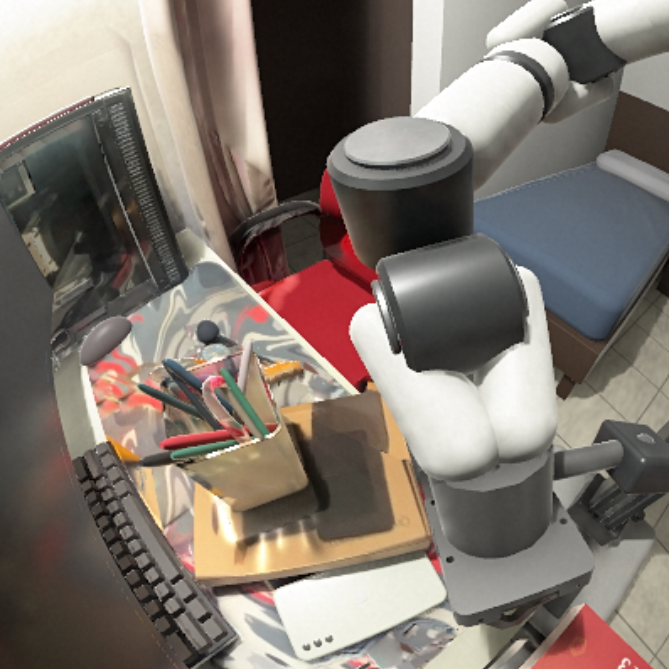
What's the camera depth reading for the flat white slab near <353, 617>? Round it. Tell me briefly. The distance from the camera to the flat white slab near <353, 617> is 0.27 metres.
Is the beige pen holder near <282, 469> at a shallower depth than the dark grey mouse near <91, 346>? Yep.
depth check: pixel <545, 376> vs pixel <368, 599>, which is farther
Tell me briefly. In this photo, of pixel <545, 376> and pixel <368, 599>, the more distant one is pixel <368, 599>.
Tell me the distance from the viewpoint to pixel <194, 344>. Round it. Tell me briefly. Pixel <194, 344> is at a depth of 0.54 metres.
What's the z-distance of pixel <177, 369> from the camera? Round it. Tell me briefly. From the viewpoint of this photo, pixel <177, 369> is 0.30 metres away.
